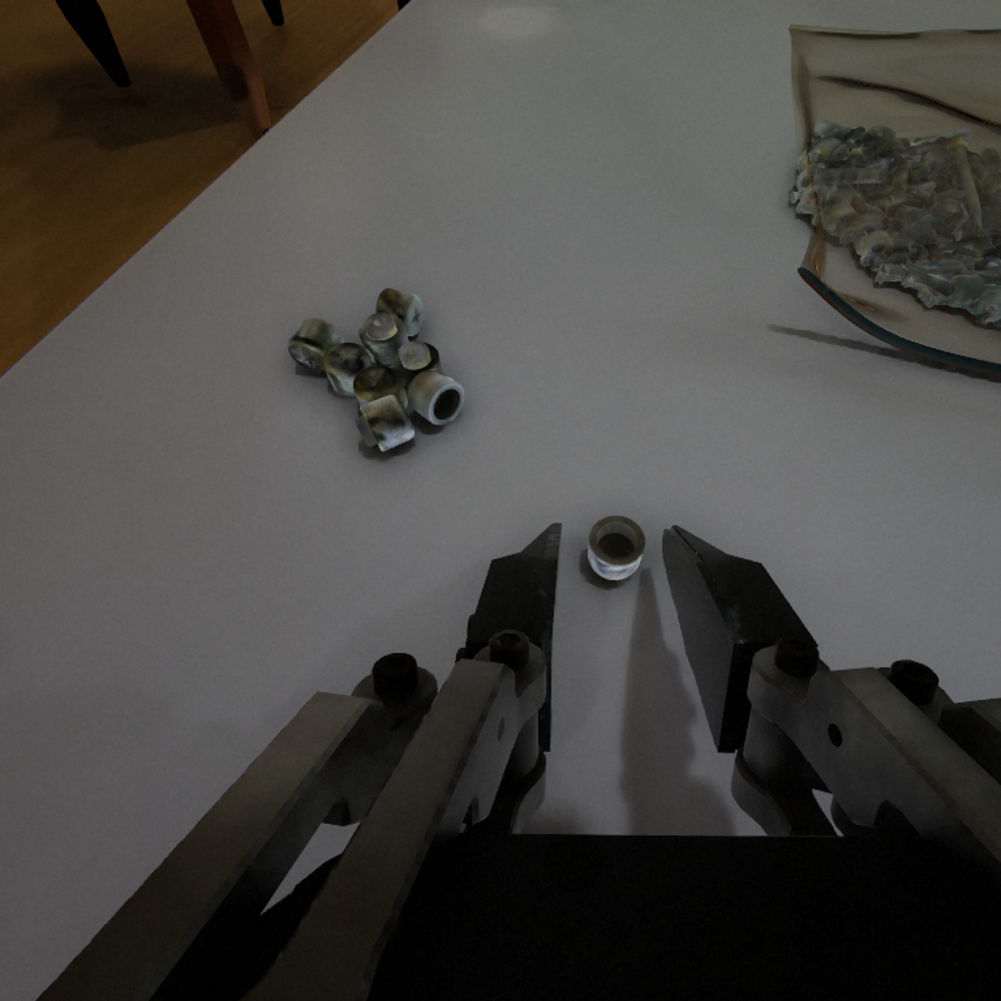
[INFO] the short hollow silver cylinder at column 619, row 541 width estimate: 1.5 centimeters
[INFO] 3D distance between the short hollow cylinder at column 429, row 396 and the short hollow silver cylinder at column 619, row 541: 7.2 centimeters
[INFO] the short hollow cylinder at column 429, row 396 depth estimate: 16.4 centimeters
